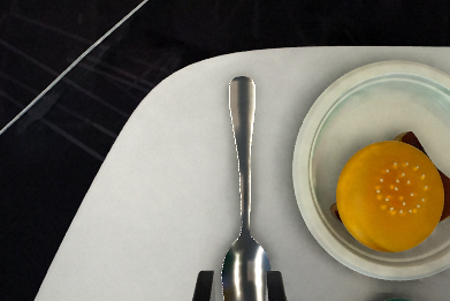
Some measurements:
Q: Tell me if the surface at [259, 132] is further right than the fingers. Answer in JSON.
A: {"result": true}
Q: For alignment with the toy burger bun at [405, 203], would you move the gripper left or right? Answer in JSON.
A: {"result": "right"}
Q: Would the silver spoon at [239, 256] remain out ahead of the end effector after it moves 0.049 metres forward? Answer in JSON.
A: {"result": true}
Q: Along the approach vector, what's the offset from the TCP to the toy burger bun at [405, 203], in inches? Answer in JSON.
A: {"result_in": 3.6}
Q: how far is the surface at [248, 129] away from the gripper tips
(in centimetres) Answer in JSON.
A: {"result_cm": 13.0}
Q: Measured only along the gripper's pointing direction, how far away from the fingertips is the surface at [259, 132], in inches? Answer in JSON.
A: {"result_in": 4.8}
